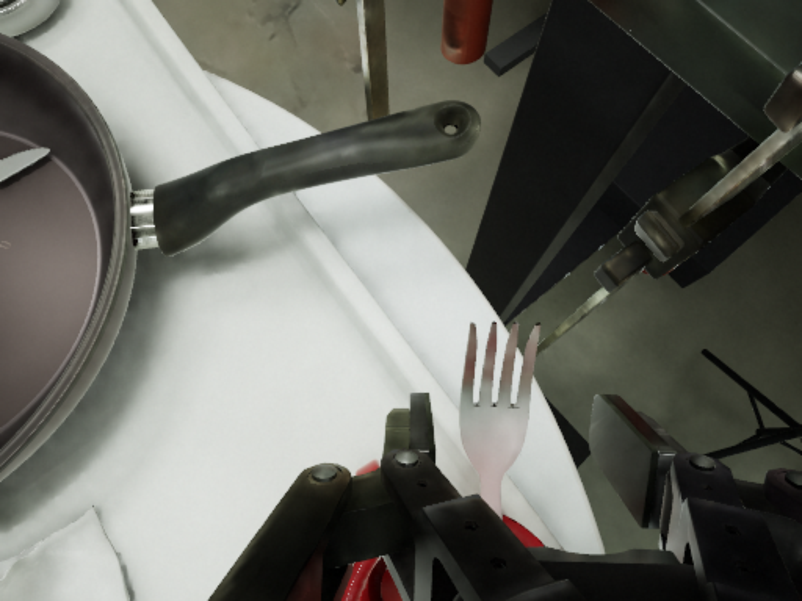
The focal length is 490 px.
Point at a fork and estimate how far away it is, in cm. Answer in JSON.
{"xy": [505, 434], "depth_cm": 17.6}
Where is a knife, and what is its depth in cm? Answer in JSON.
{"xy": [21, 161], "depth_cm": 32.4}
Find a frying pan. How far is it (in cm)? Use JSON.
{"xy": [44, 360], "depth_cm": 29.1}
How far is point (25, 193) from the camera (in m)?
0.323
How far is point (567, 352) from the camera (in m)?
1.038
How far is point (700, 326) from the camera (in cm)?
105.5
